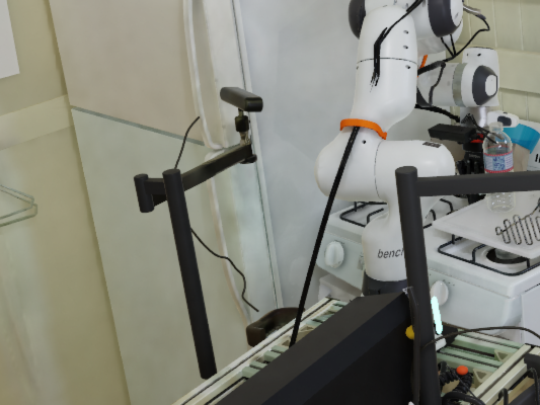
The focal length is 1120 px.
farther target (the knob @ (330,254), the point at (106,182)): point at (106,182)
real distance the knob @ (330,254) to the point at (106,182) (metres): 0.7
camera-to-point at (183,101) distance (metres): 2.6
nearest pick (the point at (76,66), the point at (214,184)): point at (214,184)
